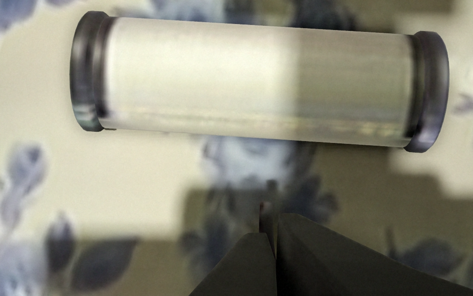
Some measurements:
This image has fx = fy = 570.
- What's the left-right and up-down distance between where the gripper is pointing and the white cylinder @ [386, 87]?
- right by 1.9cm; up by 2.0cm
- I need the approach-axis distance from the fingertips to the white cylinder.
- 1.9cm
